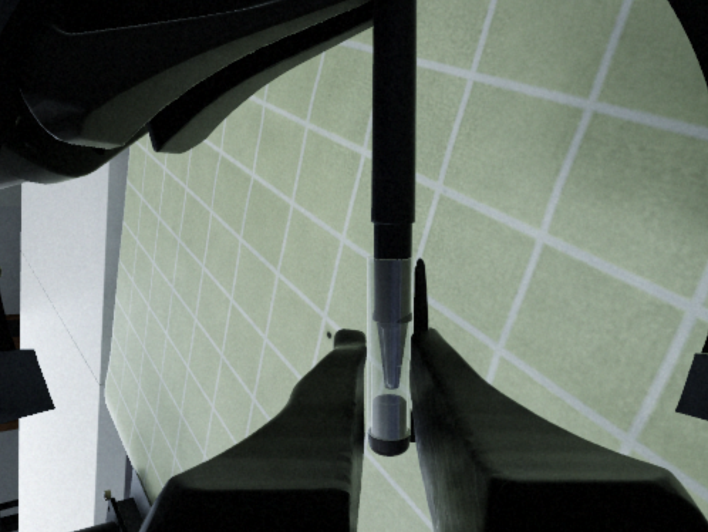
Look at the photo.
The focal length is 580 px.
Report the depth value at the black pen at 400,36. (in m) 0.114 m.
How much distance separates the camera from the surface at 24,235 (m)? 1.046 m.
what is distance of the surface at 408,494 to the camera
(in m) 0.228 m.
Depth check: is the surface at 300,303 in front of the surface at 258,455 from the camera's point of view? No.
